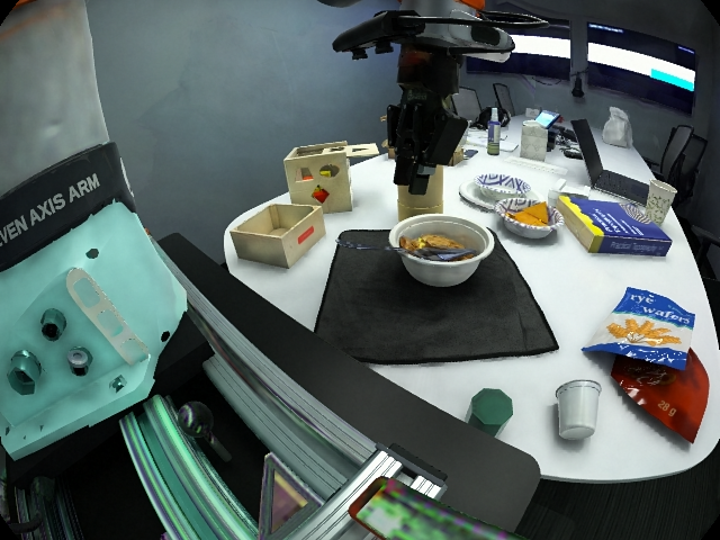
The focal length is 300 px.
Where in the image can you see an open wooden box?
(305,227)

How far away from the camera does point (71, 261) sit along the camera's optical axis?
109 mm

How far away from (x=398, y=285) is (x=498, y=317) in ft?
0.498

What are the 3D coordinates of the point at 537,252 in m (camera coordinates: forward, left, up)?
(0.478, -0.321, 0.032)

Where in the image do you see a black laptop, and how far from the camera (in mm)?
(615, 186), 734 mm

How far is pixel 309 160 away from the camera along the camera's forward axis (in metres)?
0.613

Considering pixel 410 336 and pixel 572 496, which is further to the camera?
pixel 572 496

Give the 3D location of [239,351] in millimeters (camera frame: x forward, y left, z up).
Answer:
(185, 81, -55)

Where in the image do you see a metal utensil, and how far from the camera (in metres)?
[428,255], 0.408 metres

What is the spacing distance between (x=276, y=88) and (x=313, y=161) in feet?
5.051

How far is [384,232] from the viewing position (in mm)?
569

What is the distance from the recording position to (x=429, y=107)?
280 millimetres

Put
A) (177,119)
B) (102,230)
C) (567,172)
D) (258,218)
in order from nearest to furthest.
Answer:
(102,230) < (258,218) < (567,172) < (177,119)

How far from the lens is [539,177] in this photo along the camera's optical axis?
2.727 ft

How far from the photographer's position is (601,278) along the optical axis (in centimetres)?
39.6

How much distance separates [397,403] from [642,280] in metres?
0.528

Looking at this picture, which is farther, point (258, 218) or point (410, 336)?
point (258, 218)

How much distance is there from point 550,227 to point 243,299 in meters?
0.519

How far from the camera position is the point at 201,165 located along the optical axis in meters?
1.540

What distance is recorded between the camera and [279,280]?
483 millimetres

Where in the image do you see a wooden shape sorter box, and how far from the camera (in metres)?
[304, 159], 0.611 metres
